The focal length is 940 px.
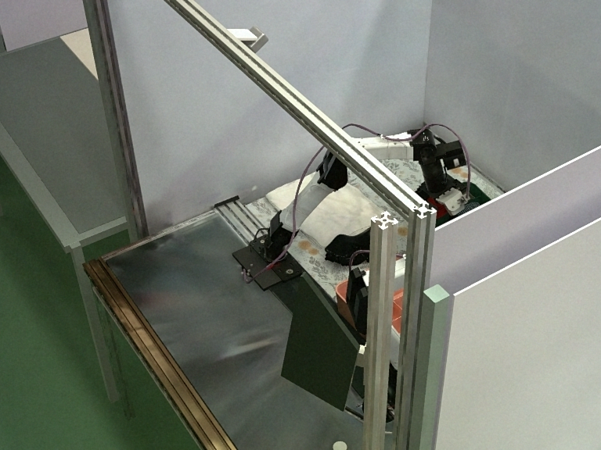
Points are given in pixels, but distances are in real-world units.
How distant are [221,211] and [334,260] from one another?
434mm

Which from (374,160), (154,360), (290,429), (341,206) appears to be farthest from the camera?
(341,206)

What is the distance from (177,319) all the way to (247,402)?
359 millimetres

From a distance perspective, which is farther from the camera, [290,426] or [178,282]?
[178,282]

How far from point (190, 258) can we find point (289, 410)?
634mm

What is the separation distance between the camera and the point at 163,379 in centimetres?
246.5

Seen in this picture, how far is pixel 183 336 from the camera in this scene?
2.570 metres

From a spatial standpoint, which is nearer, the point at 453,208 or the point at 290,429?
the point at 290,429

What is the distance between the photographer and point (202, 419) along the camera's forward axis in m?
2.364

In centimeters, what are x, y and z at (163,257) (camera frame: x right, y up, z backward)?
(-40.6, -9.7, -280.4)

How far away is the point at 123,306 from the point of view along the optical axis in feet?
8.740

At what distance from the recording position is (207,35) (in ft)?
5.983

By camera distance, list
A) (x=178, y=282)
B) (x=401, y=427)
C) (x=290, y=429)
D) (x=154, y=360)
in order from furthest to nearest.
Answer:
(x=178, y=282) → (x=154, y=360) → (x=290, y=429) → (x=401, y=427)

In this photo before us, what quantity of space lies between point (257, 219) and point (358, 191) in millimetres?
342

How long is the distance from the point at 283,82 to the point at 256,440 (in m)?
1.020

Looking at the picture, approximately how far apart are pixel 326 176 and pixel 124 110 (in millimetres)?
588

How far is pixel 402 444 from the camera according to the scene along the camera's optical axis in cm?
176.6

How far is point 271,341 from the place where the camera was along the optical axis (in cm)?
254.9

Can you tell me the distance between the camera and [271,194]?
2978mm

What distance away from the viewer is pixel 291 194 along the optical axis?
2.973 m

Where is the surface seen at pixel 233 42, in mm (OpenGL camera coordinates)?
(-127, 346, -1779)

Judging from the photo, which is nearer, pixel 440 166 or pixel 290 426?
pixel 290 426

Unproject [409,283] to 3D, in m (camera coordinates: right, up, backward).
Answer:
(0.176, -0.094, -1.506)
